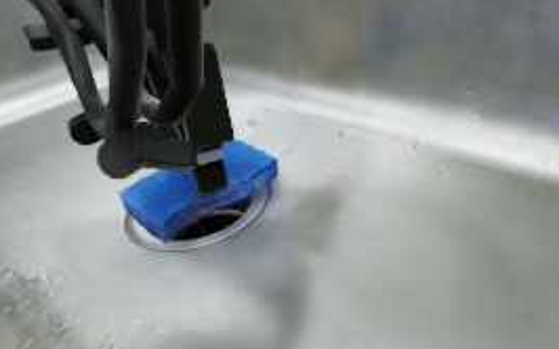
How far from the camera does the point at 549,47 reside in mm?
278

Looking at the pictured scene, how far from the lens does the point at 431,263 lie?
24.5 cm

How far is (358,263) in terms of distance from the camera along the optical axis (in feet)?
0.858

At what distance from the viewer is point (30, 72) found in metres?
0.601

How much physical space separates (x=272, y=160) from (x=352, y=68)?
13.5 centimetres

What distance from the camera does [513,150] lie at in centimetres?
30.7

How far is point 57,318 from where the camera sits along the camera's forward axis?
0.273 metres

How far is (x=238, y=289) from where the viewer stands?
268 mm

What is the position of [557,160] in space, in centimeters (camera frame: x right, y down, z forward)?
(21.2, -0.9, 28.5)

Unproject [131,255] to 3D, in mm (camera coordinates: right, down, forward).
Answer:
(-99, 62, 324)

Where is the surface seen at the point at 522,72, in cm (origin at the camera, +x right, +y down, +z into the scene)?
(18.9, -7.5, 29.9)

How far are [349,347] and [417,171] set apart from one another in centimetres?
16.8

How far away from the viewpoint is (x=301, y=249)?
0.942ft

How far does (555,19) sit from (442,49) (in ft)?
0.291

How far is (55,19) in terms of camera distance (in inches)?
5.16
